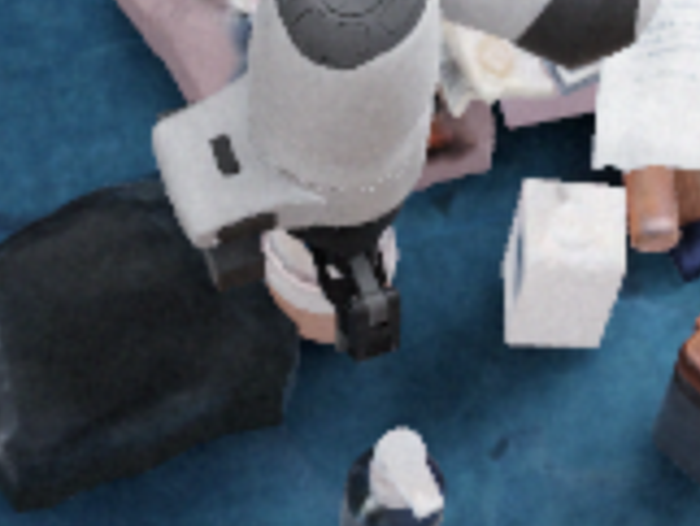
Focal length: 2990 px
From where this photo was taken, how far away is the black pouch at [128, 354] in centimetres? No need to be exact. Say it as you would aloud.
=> One hundred fifty-nine centimetres.
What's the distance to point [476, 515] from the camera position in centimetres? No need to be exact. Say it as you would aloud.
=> One hundred sixty-one centimetres.
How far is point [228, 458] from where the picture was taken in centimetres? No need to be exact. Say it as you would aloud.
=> One hundred sixty-two centimetres.
